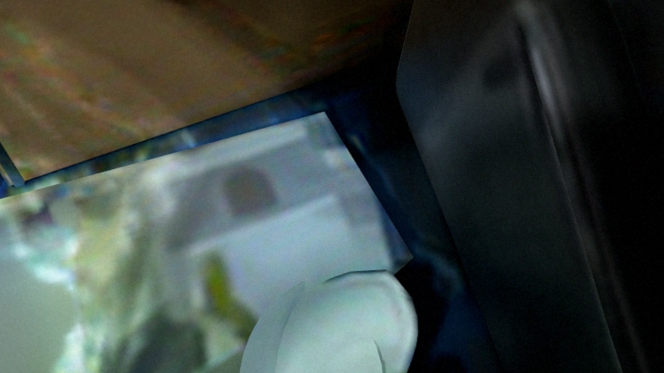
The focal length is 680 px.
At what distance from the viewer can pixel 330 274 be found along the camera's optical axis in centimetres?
15.0

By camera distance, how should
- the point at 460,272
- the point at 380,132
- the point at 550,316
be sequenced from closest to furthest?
1. the point at 550,316
2. the point at 460,272
3. the point at 380,132

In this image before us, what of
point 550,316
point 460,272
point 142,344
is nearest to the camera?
point 550,316

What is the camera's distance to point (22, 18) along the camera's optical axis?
0.13 metres

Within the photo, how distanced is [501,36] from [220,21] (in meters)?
0.07

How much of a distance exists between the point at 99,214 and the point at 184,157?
0.078ft

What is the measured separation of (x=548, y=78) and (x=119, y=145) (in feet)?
0.36

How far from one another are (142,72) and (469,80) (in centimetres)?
7.4

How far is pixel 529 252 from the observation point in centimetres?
11.7

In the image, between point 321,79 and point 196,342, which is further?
point 321,79

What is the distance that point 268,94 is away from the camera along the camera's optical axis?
0.18 meters

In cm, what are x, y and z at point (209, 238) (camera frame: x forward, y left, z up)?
(14.9, 2.7, -1.1)

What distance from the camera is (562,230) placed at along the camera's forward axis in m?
0.10

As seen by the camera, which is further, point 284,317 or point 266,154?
point 266,154

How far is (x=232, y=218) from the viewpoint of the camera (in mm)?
153

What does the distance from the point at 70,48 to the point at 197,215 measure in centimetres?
4.4

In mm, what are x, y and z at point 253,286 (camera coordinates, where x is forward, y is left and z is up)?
(145, 17, -21)

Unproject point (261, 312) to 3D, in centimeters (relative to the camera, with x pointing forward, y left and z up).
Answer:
(14.2, 1.5, -2.6)

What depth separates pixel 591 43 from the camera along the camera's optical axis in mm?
102

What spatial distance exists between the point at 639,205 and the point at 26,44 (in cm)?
11.5

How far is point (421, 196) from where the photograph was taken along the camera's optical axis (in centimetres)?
16.7

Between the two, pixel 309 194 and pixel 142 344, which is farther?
pixel 309 194

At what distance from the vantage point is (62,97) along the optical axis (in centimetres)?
15.0
